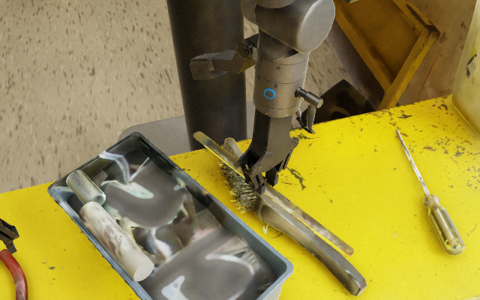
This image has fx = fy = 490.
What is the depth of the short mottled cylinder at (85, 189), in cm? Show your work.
Actual size ≈ 3.0 cm
Endpoints: (78, 197), (93, 182)
Size in the image = √((93 − 78)² + (197 − 182)²) = 21 px
Distance from the camera = focal length × actual size / size in the image = 490 × 3.0 / 21 = 70.0 cm
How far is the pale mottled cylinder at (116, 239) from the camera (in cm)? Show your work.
Actual size ≈ 3.1 cm
Endpoints: (106, 248), (125, 232)
Size in the image = √((125 − 106)² + (248 − 232)²) = 25 px
Distance from the camera = focal length × actual size / size in the image = 490 × 3.1 / 25 = 60.8 cm
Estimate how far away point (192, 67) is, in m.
0.641
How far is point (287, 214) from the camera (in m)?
0.733
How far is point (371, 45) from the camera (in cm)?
137.2
